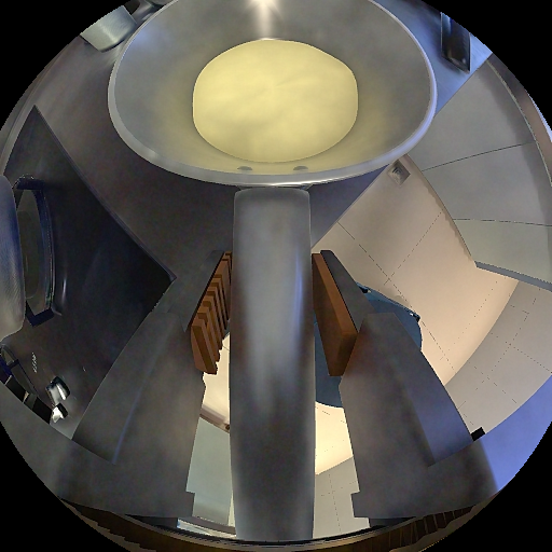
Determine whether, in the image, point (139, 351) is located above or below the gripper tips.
below
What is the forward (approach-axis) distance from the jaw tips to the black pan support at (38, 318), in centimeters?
3.1cm
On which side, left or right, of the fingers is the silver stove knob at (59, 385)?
left
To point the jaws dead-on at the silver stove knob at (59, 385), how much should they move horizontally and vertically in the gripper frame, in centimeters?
left 33.2cm / down 19.9cm
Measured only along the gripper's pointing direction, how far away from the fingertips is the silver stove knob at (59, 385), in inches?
0.4in
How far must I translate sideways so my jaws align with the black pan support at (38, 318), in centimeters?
left 27.5cm
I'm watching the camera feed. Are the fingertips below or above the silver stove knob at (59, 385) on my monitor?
above
